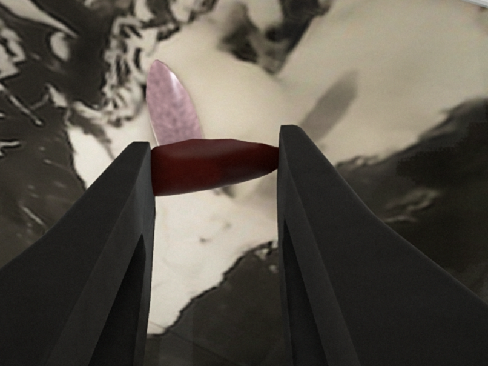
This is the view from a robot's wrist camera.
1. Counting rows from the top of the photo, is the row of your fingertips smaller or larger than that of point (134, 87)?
Larger.
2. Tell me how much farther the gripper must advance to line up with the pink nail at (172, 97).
33 millimeters.
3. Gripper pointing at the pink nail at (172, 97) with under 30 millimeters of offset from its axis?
Yes.
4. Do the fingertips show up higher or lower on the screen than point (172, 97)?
Lower.
